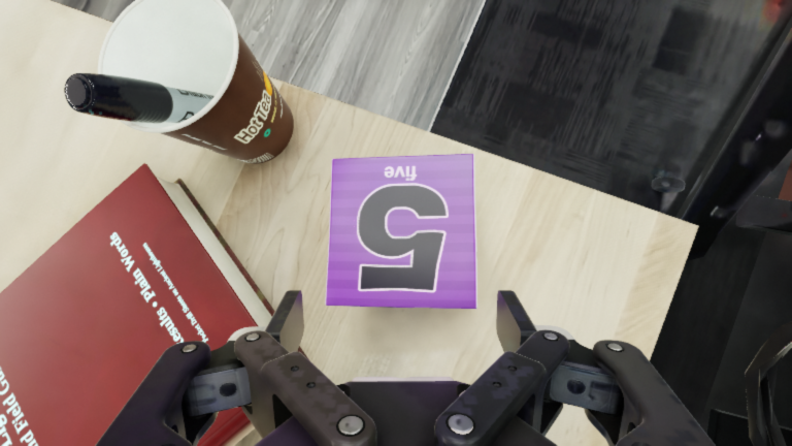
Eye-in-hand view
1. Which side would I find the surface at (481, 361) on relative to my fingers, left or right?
right
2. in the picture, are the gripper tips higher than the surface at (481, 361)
yes
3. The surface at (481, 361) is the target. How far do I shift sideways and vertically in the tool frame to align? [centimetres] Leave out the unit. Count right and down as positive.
5.5, 7.9
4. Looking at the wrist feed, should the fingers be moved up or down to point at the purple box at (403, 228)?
up
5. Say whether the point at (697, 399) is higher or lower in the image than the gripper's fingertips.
lower
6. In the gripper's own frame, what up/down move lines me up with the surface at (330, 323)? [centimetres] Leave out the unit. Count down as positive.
6.5
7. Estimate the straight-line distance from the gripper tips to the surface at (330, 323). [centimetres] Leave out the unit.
12.3
